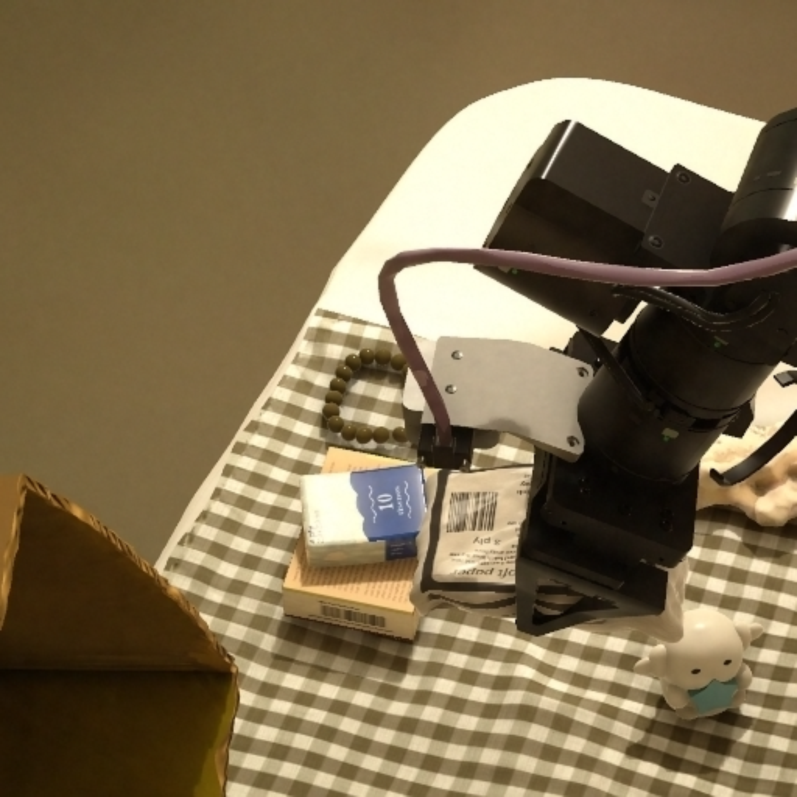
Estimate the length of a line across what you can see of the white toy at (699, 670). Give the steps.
Physical span ≈ 6.0 cm
Endpoints: (669, 703), (745, 623)
Span in pixels = √((745 − 669)² + (703 − 623)²) = 110 px
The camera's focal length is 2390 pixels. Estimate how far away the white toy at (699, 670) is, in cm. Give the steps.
Depth = focal length × physical span ÷ span in pixels = 2390 × 6.0 ÷ 110 = 130.4 cm
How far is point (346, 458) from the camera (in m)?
1.398
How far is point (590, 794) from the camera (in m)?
1.268
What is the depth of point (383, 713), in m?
1.322
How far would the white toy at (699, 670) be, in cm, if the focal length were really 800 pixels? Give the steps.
Depth = focal length × physical span ÷ span in pixels = 800 × 6.0 ÷ 110 = 43.6 cm
